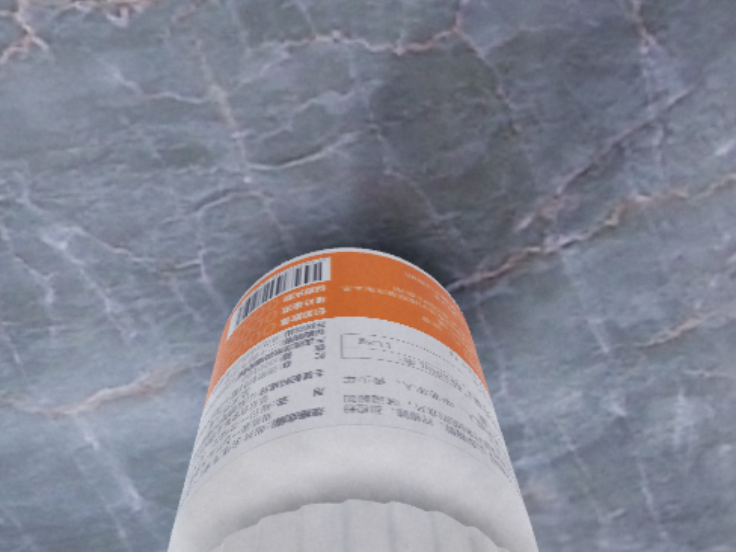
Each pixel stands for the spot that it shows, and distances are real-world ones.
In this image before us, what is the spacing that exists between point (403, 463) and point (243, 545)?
0.018 meters

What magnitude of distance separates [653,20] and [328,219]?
0.062 metres

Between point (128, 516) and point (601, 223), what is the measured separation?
0.108 m

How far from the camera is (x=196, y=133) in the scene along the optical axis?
0.147m

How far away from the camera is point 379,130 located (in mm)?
147

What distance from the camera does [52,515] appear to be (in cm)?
17.6

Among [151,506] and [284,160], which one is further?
[151,506]

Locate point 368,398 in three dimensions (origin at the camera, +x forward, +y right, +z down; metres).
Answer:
(0.100, 0.000, 0.014)

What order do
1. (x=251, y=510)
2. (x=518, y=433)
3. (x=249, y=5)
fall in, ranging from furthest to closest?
(x=518, y=433) → (x=249, y=5) → (x=251, y=510)

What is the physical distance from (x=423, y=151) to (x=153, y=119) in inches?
1.78

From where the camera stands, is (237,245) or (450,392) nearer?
(450,392)

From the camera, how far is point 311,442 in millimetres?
92

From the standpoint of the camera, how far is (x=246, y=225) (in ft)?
0.502

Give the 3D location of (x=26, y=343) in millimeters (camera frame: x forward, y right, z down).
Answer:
(161, -63, 12)

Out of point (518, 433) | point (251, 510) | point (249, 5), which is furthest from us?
point (518, 433)

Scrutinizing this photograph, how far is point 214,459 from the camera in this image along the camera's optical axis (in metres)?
0.100

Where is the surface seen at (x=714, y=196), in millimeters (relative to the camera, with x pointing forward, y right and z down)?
(152, 60, -14)

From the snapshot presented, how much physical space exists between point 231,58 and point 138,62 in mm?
15

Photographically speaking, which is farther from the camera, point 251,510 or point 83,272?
point 83,272

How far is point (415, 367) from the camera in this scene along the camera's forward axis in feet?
0.359

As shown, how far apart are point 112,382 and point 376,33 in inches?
3.16

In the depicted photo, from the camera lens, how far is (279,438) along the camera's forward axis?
95mm

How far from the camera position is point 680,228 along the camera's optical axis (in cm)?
15.4
